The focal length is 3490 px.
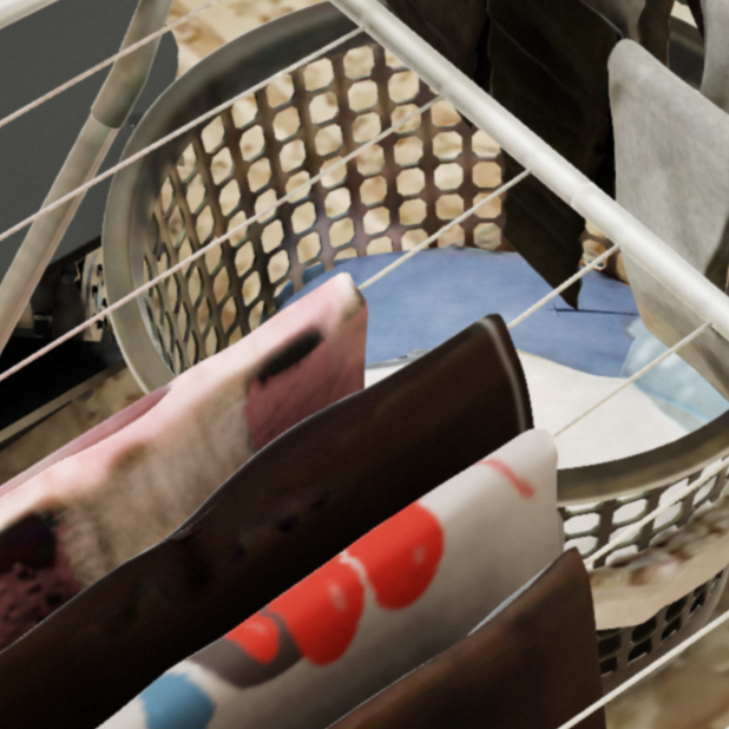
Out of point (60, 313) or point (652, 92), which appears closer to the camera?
point (652, 92)

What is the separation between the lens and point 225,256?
2316mm

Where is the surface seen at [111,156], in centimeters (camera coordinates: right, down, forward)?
(-16.5, -13.6, 227.3)

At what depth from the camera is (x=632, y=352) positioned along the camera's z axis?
2294 mm

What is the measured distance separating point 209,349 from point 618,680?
0.43m

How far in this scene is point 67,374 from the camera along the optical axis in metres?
2.31

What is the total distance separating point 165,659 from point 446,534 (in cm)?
13.2

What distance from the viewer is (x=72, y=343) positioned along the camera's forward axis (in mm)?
2326

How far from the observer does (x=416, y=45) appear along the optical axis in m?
1.62

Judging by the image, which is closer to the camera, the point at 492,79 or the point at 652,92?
the point at 652,92

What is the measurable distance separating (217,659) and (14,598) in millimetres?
123

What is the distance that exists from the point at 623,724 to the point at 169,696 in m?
0.91

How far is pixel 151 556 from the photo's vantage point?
1460mm

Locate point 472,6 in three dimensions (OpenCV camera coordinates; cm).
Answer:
(5.2, -17.2, 167.4)

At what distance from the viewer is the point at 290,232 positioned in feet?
7.76

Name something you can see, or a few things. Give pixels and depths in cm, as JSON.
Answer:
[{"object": "black laundry basket", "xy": [132, 215], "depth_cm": 217.0}]

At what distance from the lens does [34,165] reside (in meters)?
2.27

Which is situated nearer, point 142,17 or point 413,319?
point 142,17
